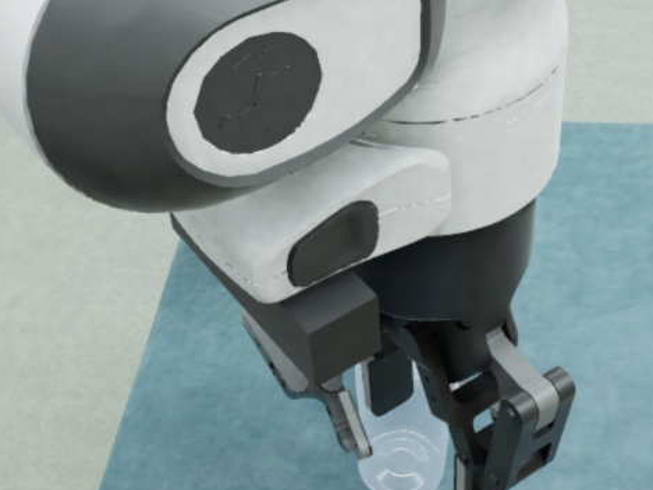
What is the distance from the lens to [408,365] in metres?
0.547

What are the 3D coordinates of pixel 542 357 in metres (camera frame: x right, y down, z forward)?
(0.152, 0.079, 0.883)

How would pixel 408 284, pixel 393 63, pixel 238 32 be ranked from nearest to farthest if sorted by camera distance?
1. pixel 238 32
2. pixel 393 63
3. pixel 408 284

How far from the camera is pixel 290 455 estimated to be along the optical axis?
83.5 centimetres

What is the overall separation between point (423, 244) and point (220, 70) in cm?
13.9

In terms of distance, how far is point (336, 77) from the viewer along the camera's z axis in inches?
11.75

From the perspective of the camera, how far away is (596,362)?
876 millimetres

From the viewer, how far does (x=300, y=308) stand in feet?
1.230

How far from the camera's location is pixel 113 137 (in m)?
0.283

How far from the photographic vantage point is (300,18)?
0.282 m

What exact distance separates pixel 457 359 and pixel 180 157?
19.1 cm

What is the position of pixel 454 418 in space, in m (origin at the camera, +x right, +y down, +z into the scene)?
(0.048, 0.065, 0.469)

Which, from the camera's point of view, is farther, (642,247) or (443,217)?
(642,247)

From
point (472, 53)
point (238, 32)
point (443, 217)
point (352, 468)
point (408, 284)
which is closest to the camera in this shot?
point (238, 32)

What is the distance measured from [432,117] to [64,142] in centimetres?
11.5

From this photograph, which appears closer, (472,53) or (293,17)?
(293,17)

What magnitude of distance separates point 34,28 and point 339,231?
125 mm

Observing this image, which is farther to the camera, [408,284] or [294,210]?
[408,284]

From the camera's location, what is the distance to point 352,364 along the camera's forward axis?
38.9cm

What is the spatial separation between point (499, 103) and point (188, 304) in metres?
0.614

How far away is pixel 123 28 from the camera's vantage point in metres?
0.269

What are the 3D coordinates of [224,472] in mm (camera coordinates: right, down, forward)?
(-67, 150, 829)

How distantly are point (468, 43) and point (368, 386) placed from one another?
0.755ft
